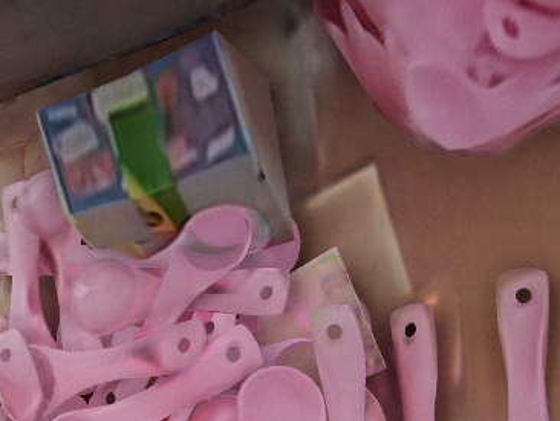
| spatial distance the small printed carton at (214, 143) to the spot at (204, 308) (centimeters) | 7.4 |
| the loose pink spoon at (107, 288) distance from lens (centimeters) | 55.9 |
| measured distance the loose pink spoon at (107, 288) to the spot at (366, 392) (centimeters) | 13.4 |
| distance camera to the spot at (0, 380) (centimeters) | 57.4 |
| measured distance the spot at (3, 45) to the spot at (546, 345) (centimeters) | 25.5 |
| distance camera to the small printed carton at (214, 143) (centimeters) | 51.9 |
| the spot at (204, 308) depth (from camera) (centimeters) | 53.8 |
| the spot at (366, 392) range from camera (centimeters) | 49.8 |
